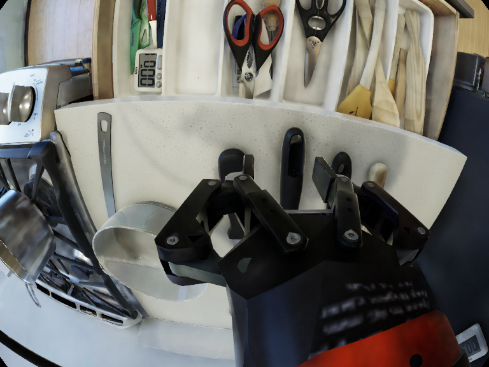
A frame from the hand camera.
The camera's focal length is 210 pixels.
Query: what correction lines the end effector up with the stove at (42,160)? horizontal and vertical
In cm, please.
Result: 30.6 to the left / 0.7 up
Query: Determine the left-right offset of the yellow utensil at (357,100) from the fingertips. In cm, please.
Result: 14.5 to the right
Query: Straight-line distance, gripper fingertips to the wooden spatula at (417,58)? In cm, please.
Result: 37.3
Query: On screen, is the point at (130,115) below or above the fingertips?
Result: above
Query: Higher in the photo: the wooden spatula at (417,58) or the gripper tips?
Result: the wooden spatula at (417,58)
